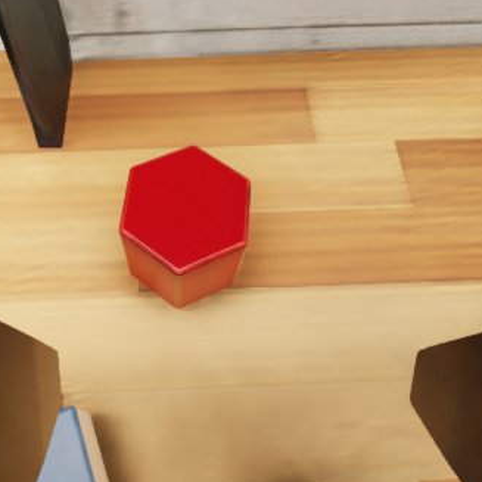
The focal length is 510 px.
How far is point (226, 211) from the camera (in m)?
0.149
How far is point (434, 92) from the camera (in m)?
0.220
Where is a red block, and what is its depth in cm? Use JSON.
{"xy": [164, 233], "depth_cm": 14.6}
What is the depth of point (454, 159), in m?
0.204
